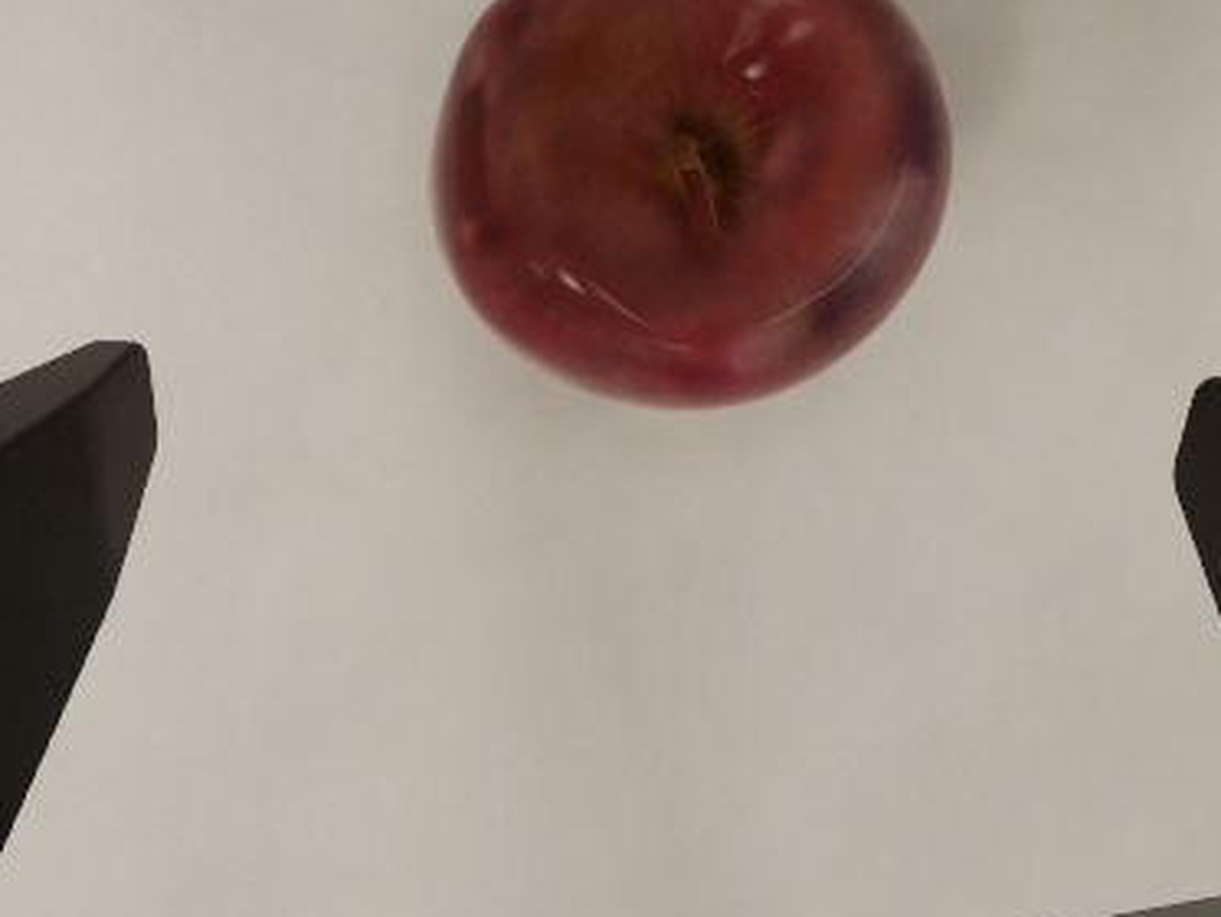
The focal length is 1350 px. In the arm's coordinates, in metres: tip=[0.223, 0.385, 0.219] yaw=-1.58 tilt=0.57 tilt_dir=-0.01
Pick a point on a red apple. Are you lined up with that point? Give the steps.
Red apple: pixel (718, 99)
Spot straight below the gripper: (604, 446)
Gap right in the picture: about 0.013 m
Gap up in the picture: about 0.046 m
Picture right, in the arm's axes = (cos(yaw), sin(yaw)) = (cos(-1.58), sin(-1.58)) = (-0.009, -1.000)
Picture up, in the arm's axes = (-sin(yaw), cos(yaw)) = (1.000, -0.009)
Move = gap right * picture right + gap up * picture up = 0.013 * (-0.009, -1.000) + 0.046 * (1.000, -0.009) = (0.046, -0.013) m
Goal = tip + move = (0.223, 0.385) + (0.046, -0.013) = (0.269, 0.372) m
Distance to move = sqrt(0.046^2 + (-0.013)^2) = 0.048 m
Lined up (within 0.02 m)? 0.048 >= 0.02, so no
